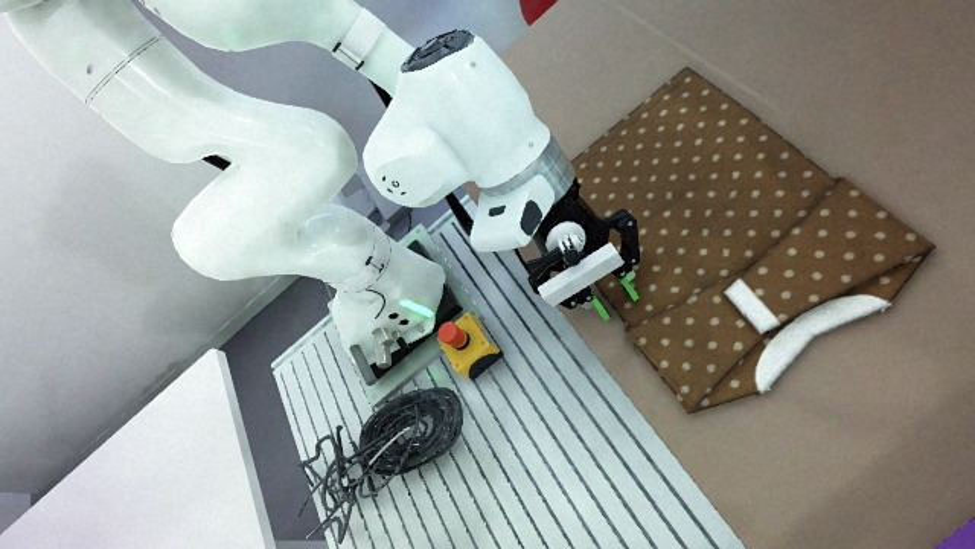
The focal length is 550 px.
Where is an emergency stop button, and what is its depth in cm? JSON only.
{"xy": [463, 346], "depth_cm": 83.9}
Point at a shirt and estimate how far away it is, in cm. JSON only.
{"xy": [838, 260], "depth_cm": 57.4}
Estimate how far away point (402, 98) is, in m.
0.493
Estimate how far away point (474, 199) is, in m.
0.849
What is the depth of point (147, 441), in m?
1.123
